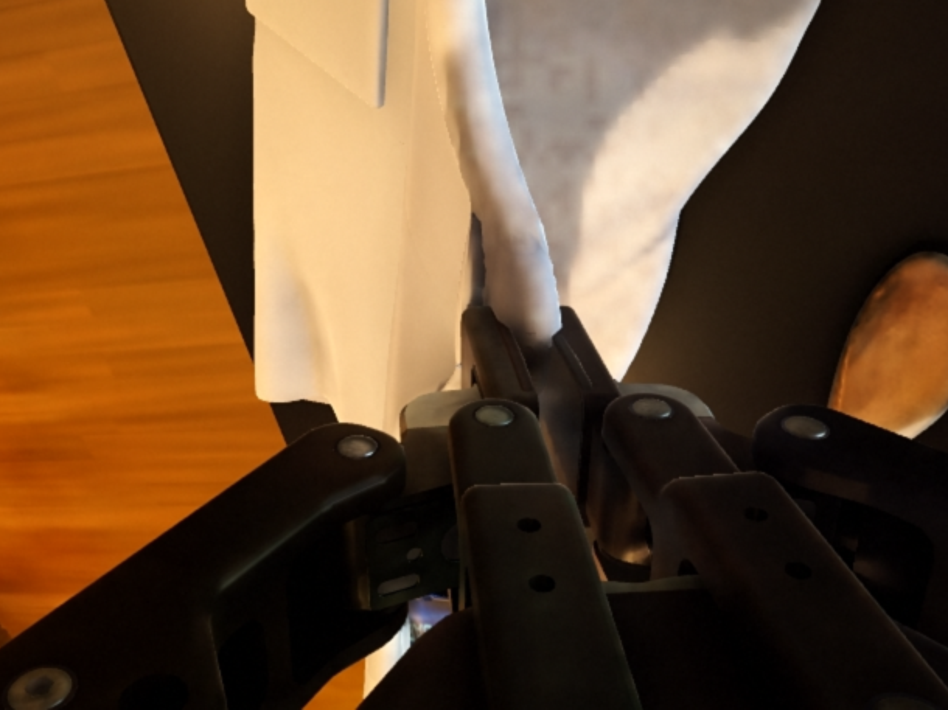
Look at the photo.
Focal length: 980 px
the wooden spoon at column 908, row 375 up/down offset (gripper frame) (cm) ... 6.8 down
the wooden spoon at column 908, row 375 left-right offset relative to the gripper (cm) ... 15.3 right
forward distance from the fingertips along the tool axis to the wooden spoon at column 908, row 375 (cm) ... 11.8
